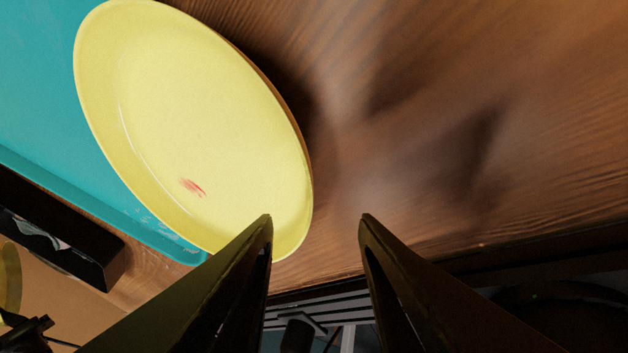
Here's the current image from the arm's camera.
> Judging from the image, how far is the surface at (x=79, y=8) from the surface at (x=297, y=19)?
Around 15.8 cm.
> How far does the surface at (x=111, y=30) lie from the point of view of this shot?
Around 11.4 cm.
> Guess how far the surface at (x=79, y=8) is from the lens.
Around 14.0 cm.
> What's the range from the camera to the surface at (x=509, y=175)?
Around 12.2 cm.
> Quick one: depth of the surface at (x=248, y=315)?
Around 7.5 cm.
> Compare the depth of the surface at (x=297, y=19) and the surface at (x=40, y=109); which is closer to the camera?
The surface at (x=297, y=19).
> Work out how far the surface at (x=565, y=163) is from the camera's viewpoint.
Around 11.1 cm.
